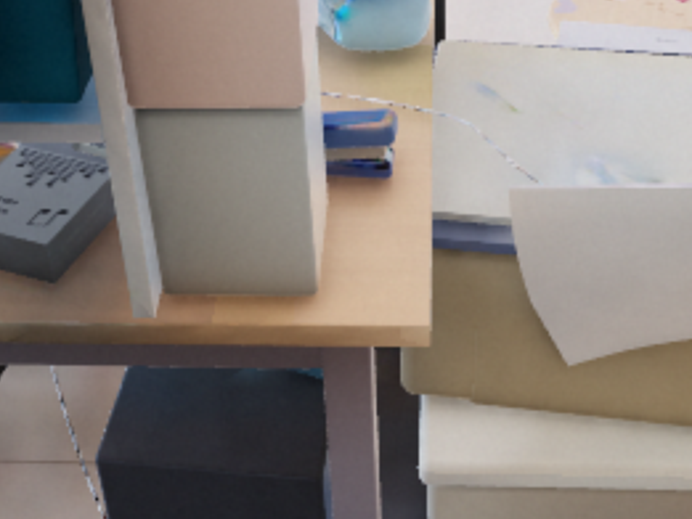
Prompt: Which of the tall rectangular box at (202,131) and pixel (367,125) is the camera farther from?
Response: pixel (367,125)

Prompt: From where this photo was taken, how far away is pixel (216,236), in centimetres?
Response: 80.8

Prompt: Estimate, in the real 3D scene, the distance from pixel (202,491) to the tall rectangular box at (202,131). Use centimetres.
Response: 46.2

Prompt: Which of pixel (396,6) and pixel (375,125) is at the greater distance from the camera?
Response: pixel (396,6)

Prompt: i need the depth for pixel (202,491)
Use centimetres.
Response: 114.3

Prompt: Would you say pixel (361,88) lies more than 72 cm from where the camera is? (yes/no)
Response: Yes

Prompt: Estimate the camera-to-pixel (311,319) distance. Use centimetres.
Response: 82.3

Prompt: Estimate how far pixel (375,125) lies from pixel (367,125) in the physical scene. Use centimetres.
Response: 0.5

